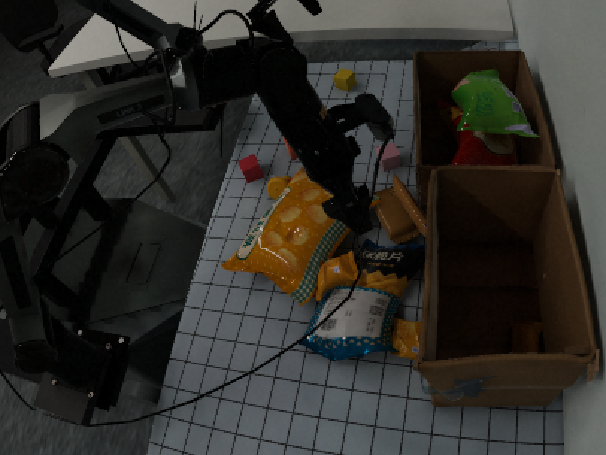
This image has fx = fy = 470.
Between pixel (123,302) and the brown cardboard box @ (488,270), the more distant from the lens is pixel (123,302).
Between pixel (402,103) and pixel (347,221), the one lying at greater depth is pixel (402,103).
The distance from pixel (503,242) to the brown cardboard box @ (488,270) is 6.2 centimetres.
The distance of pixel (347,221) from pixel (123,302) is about 62.5 centimetres.
